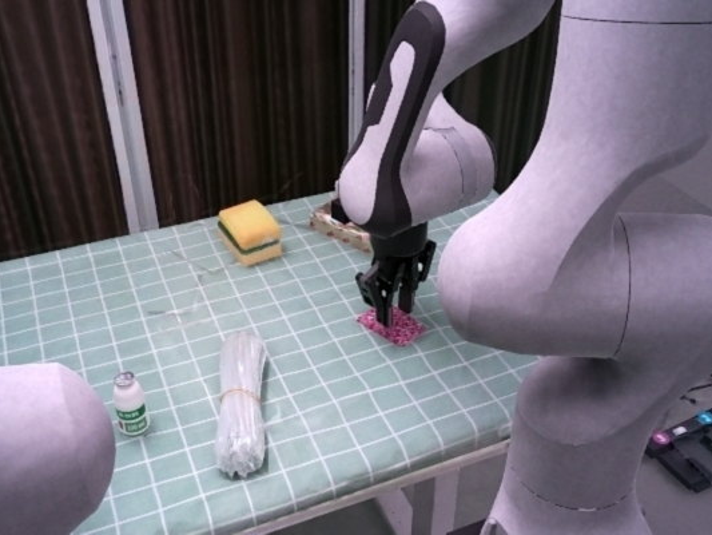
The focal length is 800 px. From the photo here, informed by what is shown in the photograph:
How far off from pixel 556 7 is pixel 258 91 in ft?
1.78

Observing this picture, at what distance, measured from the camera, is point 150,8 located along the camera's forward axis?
1.27 metres

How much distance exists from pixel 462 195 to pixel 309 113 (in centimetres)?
78.2

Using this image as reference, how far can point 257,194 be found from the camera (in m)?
1.59

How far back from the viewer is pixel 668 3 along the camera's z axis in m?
0.49

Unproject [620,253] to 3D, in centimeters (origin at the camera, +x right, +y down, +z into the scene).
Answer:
(18.4, -1.0, 56.2)

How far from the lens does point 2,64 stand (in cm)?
122.2

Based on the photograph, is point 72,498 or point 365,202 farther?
point 365,202

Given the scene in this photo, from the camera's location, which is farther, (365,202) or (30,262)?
(30,262)

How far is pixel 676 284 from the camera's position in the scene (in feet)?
1.82

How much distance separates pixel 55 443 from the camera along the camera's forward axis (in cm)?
43.7

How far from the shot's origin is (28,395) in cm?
44.5

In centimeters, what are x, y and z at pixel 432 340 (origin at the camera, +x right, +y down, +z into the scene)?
(10.4, 10.0, 110.1)

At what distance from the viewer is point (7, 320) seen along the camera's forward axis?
1.14 metres

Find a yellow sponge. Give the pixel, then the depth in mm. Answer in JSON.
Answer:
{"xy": [253, 233], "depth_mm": 1230}

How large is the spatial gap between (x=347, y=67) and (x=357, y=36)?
0.07m

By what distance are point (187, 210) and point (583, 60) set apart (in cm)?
107.3

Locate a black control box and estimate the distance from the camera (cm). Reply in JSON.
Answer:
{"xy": [709, 442], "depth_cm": 193.9}
